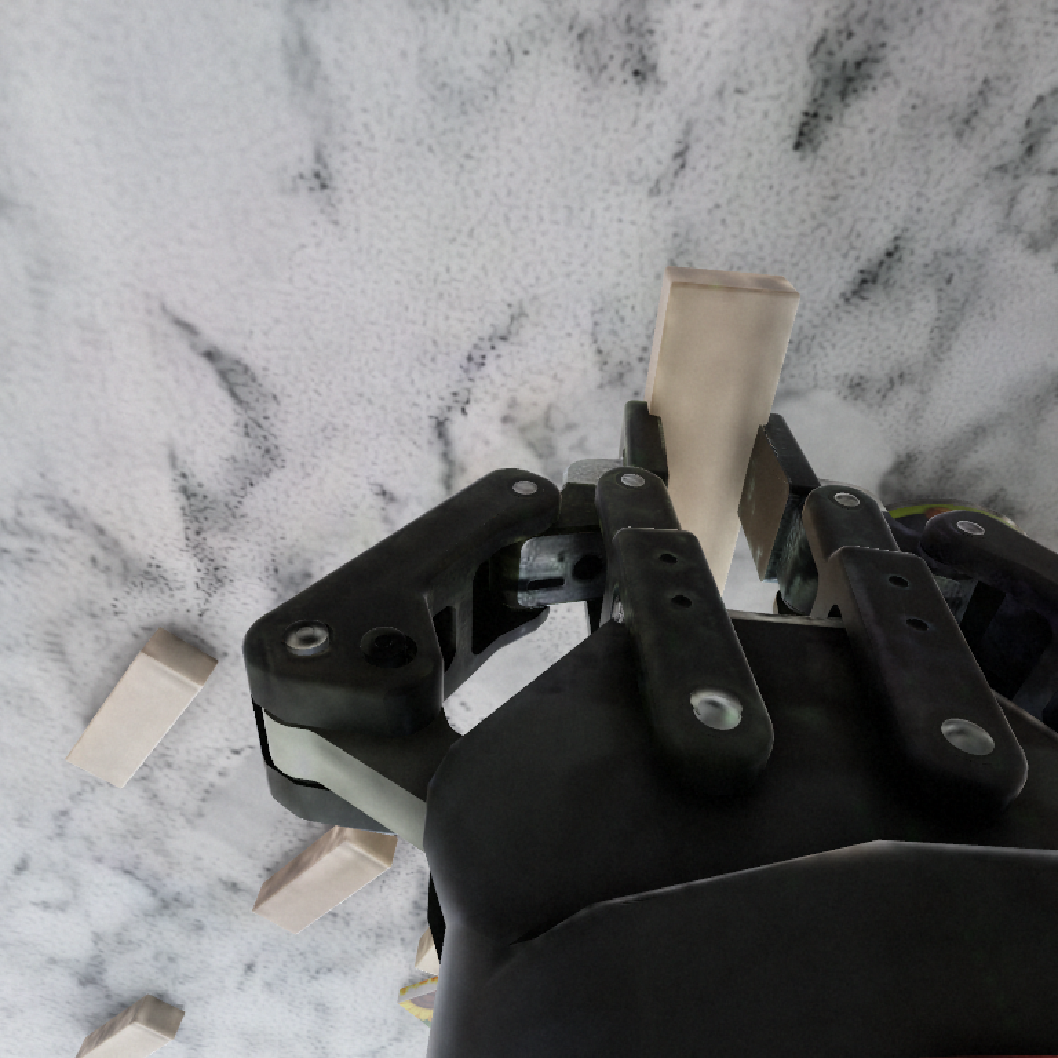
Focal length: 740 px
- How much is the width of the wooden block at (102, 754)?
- About 25 millimeters
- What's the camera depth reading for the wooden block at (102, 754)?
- About 292 millimeters
